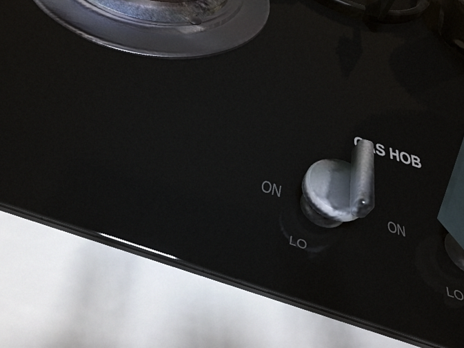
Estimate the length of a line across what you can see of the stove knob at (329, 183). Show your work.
Physical size ≈ 3.6 cm
Opposite edges: (302, 183), (374, 183)
Size in the image = 374 − 302 = 72 px
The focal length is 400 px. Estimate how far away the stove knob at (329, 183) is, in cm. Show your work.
Depth = focal length × physical size ÷ size in the image = 400 × 3.6 ÷ 72 = 20.0 cm
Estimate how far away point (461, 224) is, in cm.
7.0
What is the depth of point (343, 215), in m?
0.202
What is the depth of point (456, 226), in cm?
7.1
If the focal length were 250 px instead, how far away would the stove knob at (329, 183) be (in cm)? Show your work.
Depth = focal length × physical size ÷ size in the image = 250 × 3.6 ÷ 72 = 12.5 cm
